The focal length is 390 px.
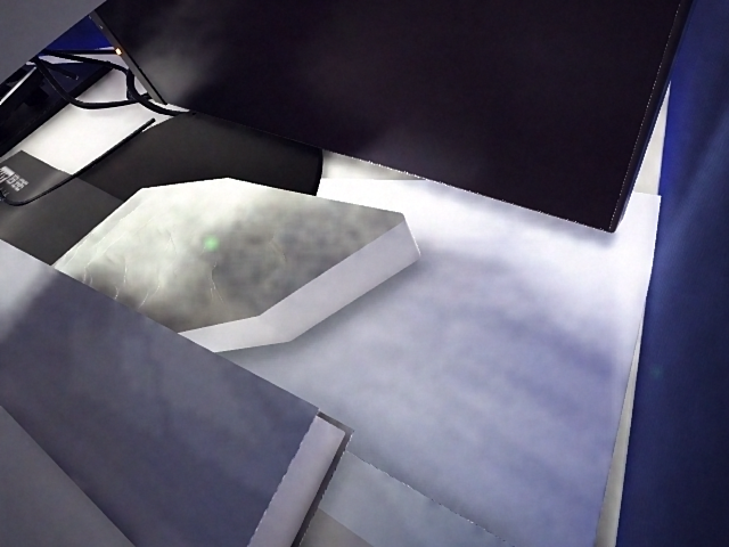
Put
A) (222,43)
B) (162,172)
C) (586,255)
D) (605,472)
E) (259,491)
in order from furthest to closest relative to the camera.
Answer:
(162,172) → (222,43) → (586,255) → (605,472) → (259,491)

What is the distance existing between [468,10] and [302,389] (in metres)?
0.129

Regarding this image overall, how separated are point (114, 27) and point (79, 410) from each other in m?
0.260

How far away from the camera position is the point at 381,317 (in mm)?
152

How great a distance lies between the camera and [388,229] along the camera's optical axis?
0.138 m

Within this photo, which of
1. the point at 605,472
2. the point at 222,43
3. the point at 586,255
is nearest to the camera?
the point at 605,472

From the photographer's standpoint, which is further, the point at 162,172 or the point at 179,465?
the point at 162,172

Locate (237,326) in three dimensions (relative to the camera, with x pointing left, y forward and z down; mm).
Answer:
(46, 140, 19)

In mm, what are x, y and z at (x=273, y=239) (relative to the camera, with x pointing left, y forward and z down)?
(35, 149, -13)

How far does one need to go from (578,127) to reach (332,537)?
0.397 feet

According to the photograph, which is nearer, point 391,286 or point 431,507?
point 431,507

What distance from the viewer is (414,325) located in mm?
146

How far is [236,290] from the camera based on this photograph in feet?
0.469

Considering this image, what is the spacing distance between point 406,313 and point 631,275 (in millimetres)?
78

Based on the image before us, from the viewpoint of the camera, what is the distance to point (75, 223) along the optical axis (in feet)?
0.822

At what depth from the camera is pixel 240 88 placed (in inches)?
8.15

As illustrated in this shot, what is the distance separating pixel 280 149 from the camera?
237 mm

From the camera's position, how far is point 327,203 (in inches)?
6.19

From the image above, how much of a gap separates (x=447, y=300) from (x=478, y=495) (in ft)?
0.213

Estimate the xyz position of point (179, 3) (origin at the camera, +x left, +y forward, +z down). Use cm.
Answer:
(8.7, 18.3, -12.7)

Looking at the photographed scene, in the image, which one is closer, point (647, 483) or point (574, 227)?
point (647, 483)

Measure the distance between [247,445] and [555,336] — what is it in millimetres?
100

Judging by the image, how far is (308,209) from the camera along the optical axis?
158 millimetres
